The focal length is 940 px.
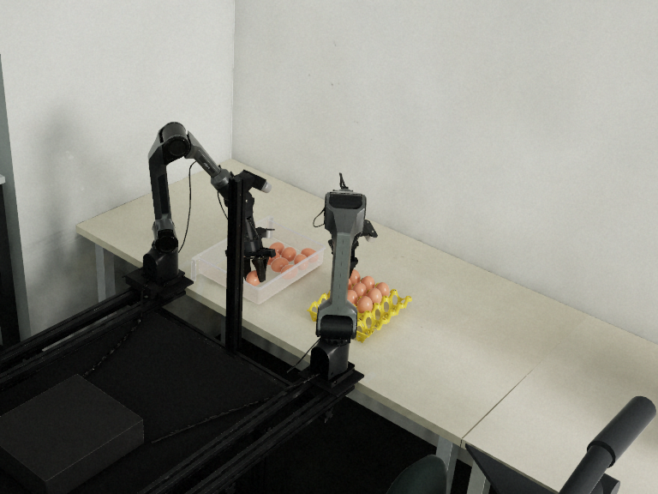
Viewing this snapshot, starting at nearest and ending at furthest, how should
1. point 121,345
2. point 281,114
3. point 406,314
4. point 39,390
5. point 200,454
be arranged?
point 200,454 < point 39,390 < point 121,345 < point 406,314 < point 281,114

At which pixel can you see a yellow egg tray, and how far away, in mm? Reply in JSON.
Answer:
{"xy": [393, 312], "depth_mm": 2514}

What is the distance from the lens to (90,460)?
196.7cm

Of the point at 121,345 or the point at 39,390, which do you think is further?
the point at 121,345

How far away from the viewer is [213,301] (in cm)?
258.2

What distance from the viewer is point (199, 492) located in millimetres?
1946

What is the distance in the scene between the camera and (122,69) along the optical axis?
2793 mm

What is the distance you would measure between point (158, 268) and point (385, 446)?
1147 millimetres

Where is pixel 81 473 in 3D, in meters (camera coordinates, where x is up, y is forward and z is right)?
(-0.475, 1.961, -0.518)

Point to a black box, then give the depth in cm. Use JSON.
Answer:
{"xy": [65, 440], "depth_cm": 198.5}

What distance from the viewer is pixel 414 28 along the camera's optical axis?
8.782 feet

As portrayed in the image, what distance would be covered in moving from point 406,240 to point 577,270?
56.1 centimetres

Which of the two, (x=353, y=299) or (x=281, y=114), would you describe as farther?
(x=281, y=114)

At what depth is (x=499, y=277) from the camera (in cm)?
280.0

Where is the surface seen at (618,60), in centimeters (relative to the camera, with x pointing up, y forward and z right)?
(46.5, 233.6, 72.1)

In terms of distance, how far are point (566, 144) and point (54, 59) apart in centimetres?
141.7

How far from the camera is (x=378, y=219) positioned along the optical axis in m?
3.027

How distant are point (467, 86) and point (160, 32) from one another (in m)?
0.954

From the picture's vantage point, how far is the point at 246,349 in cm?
364.0
